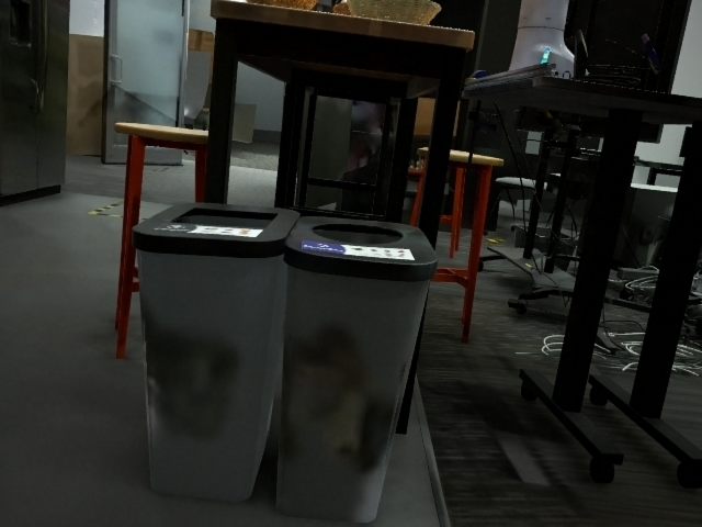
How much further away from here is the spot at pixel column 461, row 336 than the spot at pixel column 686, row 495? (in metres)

1.00 metres.

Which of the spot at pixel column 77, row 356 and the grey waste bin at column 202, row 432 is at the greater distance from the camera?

The spot at pixel column 77, row 356.

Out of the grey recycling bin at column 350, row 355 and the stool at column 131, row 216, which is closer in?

The grey recycling bin.

